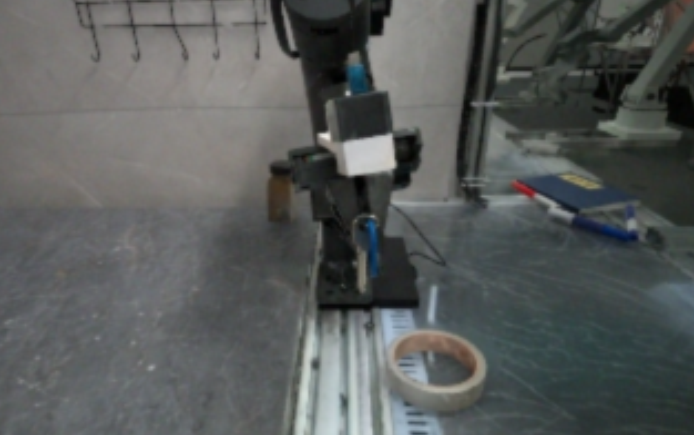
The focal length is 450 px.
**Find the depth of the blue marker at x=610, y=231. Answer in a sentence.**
The distance from the camera to the blue marker at x=610, y=231 is 74.5 cm.

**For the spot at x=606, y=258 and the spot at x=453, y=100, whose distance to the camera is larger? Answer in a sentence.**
Of the spot at x=606, y=258 and the spot at x=453, y=100, the one with the larger depth is the spot at x=453, y=100.

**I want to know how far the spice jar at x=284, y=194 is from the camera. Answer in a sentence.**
The estimated depth of the spice jar at x=284, y=194 from the camera is 78.3 cm.

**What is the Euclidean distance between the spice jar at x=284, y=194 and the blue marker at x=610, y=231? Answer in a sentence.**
The estimated distance from the blue marker at x=610, y=231 to the spice jar at x=284, y=194 is 52.6 cm.

